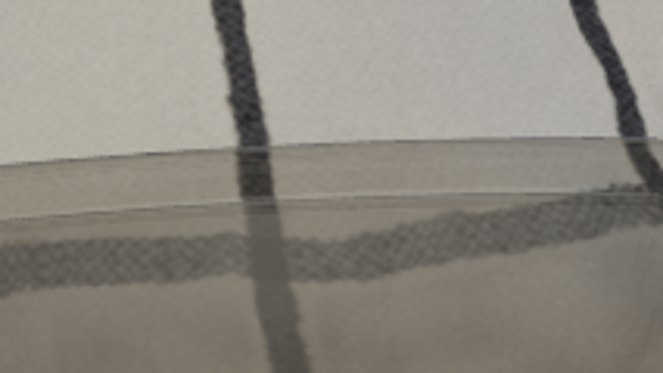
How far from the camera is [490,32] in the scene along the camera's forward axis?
212mm

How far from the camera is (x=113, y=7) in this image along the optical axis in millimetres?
215

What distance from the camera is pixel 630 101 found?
8.06 inches

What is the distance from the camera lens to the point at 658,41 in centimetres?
21.3

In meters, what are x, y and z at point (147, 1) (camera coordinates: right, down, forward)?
(-0.028, -0.029, 0.216)

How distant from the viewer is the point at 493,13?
21.4 centimetres

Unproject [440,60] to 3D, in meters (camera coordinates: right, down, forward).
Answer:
(0.016, -0.019, 0.210)

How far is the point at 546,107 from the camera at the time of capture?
204 millimetres

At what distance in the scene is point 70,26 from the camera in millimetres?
213

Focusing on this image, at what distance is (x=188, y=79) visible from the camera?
20.8 cm

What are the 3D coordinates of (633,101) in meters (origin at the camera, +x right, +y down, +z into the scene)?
(0.044, -0.013, 0.205)

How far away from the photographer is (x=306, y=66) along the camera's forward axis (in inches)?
8.32
